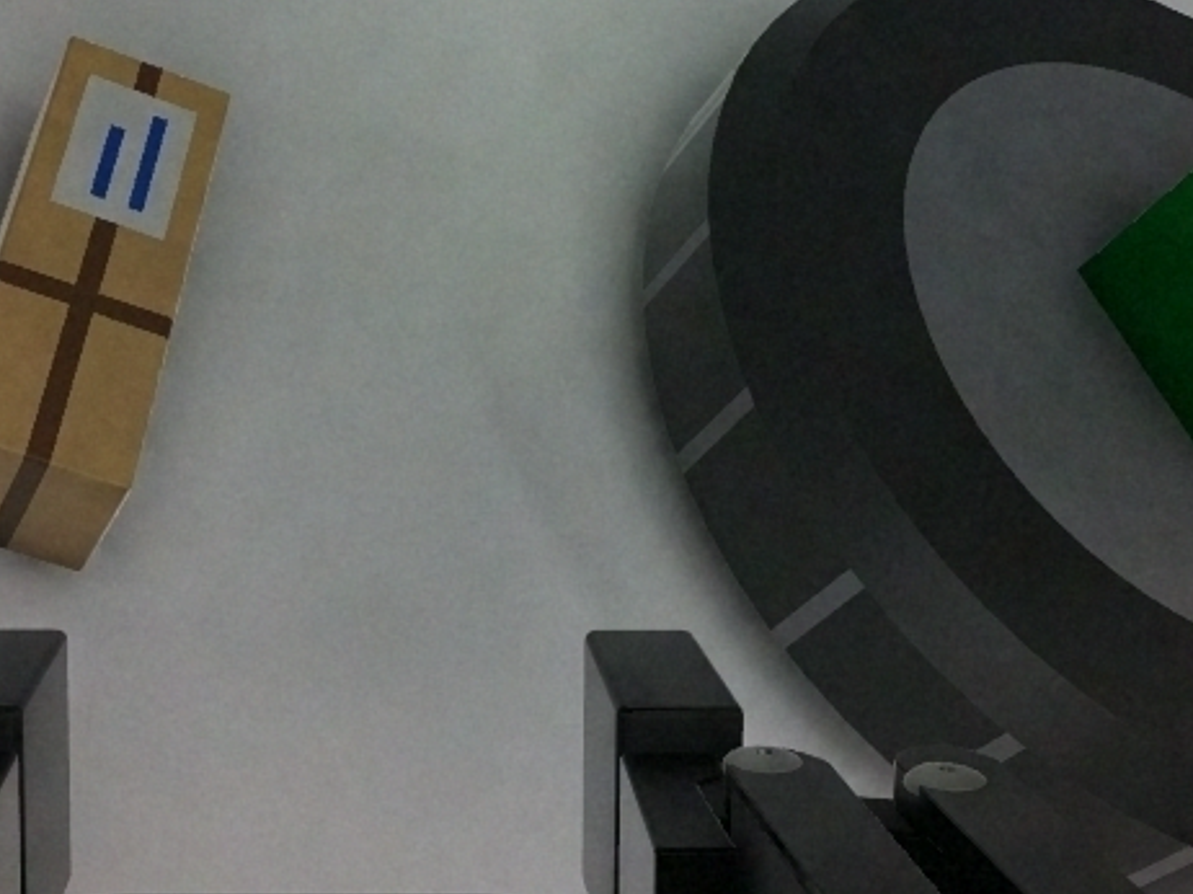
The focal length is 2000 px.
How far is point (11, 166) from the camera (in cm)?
27.9
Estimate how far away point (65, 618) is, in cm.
24.4
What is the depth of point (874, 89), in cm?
30.3
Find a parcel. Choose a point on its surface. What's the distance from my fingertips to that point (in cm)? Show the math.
Where the fingertips would meet: pixel (323, 769), depth ≈ 13.9 cm
Parcel: pixel (148, 158), depth ≈ 25.8 cm
Ahead = object depth - fingertip depth = 25.8 - 13.9 = 11.9 cm
Right of the fingertips ≈ -2.6 cm
Down from the fingertips ≈ -4.8 cm
Straight-line distance = √(ahead² + right² + down²) = √(11.9² + (-2.6)² + (-4.8)²) = 13.1 cm
